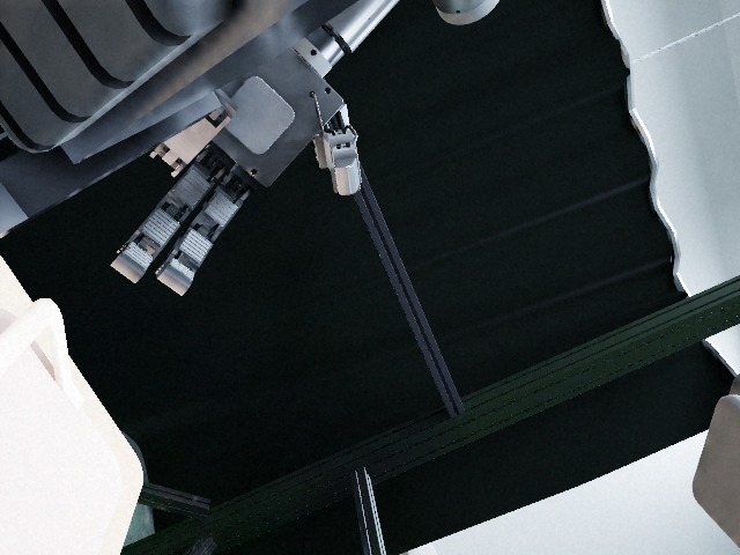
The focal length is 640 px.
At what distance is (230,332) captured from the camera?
5.836 feet

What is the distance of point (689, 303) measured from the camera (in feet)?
5.33

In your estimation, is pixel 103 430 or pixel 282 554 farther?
pixel 282 554

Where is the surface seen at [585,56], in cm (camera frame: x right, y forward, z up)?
(51.4, 151.9, 52.8)

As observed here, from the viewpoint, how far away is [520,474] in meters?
1.68

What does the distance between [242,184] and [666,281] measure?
5.016ft

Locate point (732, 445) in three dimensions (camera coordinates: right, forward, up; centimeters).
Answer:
(5.3, 9.3, -2.5)

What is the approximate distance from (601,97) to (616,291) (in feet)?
1.77

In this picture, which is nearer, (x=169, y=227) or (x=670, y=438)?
(x=169, y=227)

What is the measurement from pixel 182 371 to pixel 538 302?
3.376ft

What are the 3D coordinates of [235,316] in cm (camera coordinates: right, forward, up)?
(-37.1, 175.7, -10.7)

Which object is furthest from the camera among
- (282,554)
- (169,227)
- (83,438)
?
(282,554)

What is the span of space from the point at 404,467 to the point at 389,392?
0.994 feet

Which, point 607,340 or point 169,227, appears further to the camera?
point 607,340

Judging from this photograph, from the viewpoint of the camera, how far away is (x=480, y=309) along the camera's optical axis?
1.76m

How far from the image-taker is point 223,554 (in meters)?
1.78

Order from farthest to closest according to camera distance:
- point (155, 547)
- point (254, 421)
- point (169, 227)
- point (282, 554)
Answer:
point (254, 421) → point (282, 554) → point (155, 547) → point (169, 227)

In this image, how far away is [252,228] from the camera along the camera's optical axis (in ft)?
5.50

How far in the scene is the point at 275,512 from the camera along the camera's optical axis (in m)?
1.60

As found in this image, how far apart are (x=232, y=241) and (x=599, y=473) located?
1120 millimetres

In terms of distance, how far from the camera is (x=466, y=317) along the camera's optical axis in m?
1.77

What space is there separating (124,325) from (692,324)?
150.6cm

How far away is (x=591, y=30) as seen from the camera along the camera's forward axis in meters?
1.53
